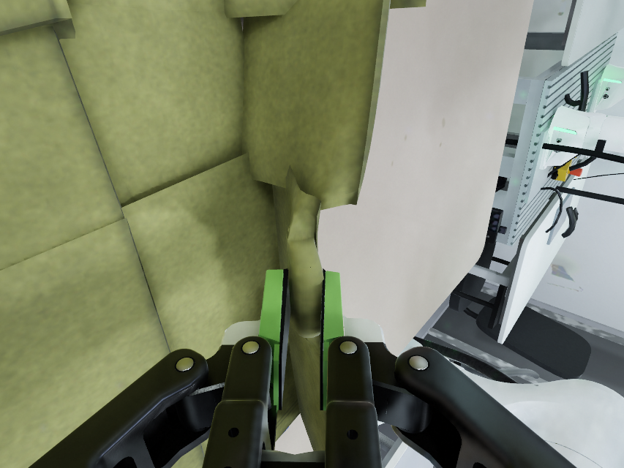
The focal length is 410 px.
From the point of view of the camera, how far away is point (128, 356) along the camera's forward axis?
0.171m

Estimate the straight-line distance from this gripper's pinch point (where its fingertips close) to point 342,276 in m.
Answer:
0.193

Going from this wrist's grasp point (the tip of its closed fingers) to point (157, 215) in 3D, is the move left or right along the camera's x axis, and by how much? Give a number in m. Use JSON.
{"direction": "left", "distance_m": 0.061}

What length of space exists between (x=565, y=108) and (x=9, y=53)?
1676 mm

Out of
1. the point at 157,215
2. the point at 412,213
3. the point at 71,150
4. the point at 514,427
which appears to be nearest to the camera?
the point at 514,427

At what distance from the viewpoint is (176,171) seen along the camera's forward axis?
0.178 meters

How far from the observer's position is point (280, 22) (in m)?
0.176

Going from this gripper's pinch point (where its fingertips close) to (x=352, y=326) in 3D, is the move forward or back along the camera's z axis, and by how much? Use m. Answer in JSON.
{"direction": "back", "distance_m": 0.031}

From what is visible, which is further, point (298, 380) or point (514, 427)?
point (298, 380)

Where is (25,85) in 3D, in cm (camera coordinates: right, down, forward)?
(-9.1, -4.7, 12.7)

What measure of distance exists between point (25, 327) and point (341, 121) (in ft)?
0.441

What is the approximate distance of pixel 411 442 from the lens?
0.118 meters

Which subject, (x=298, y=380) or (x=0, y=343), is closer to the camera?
(x=0, y=343)

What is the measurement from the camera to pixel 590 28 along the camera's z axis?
4.809ft

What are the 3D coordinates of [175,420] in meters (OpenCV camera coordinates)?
(-0.042, 0.058, 0.125)

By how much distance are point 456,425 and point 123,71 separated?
0.524 ft

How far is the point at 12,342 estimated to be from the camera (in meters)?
0.135

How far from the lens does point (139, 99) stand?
15.9 centimetres

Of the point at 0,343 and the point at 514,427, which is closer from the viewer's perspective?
the point at 514,427

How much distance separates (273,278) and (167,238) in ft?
0.179

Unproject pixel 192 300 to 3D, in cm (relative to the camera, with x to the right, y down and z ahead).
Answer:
(-5.8, 3.2, 19.7)

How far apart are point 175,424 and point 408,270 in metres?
0.377

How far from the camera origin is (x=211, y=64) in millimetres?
183

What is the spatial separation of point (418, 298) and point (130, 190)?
42.8 centimetres

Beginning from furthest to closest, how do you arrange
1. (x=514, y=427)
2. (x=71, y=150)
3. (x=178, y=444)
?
(x=71, y=150) > (x=178, y=444) > (x=514, y=427)

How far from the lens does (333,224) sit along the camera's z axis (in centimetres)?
31.7

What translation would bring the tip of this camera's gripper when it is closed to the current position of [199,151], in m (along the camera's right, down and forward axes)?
(-0.049, -0.061, 0.021)
